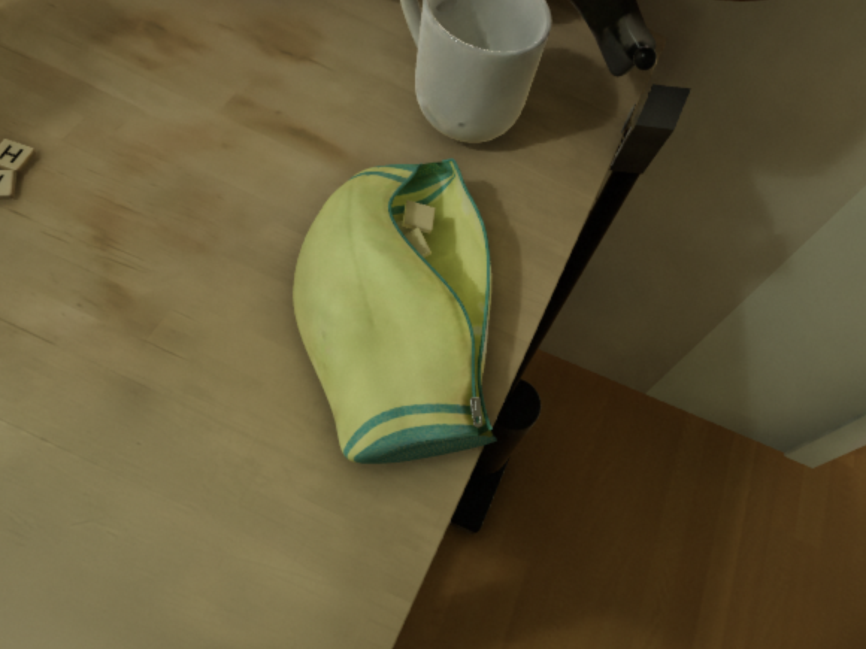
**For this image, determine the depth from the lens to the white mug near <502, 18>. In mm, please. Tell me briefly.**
Somewhere near 483 mm.

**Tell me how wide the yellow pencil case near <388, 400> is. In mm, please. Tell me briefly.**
Close to 121 mm.

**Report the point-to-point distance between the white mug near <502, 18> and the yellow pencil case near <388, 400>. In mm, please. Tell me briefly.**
About 285 mm apart.

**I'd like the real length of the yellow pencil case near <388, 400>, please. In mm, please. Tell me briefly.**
close to 180 mm

